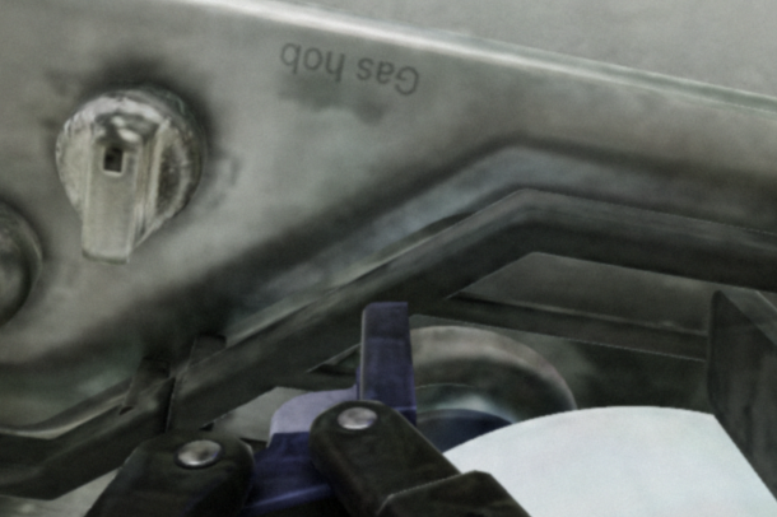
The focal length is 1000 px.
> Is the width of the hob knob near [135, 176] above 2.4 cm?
yes
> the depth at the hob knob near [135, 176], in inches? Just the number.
11.0
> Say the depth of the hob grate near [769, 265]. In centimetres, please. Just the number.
31.2
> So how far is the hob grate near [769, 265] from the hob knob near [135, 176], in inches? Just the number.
7.6
